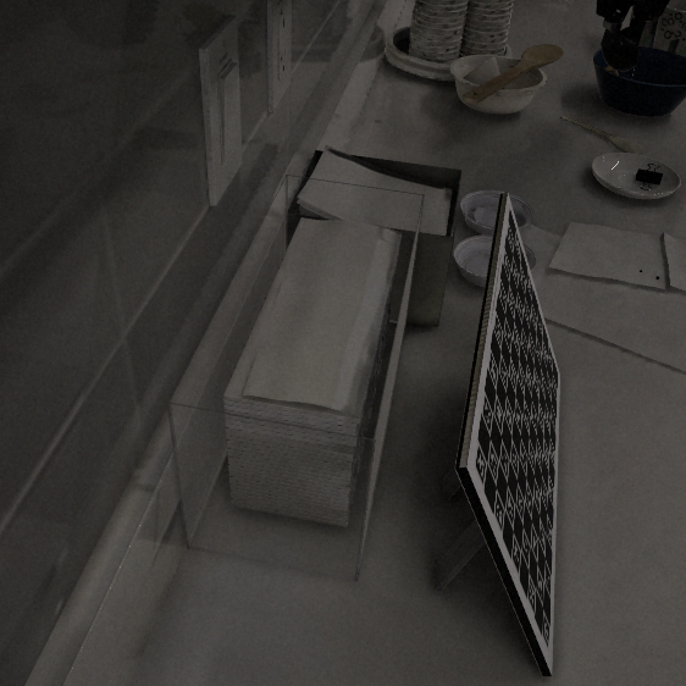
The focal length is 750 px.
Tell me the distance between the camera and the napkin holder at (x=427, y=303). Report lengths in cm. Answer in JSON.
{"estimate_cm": 76.2}
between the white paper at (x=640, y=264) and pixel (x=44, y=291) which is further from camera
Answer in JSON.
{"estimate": "white paper at (x=640, y=264)"}
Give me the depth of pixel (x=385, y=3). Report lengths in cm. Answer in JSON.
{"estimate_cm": 128.0}
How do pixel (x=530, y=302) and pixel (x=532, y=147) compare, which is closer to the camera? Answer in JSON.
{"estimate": "pixel (x=530, y=302)"}
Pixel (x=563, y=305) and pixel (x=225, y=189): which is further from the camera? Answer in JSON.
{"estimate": "pixel (x=563, y=305)"}
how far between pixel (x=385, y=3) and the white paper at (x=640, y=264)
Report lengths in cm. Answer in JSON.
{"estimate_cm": 69.0}
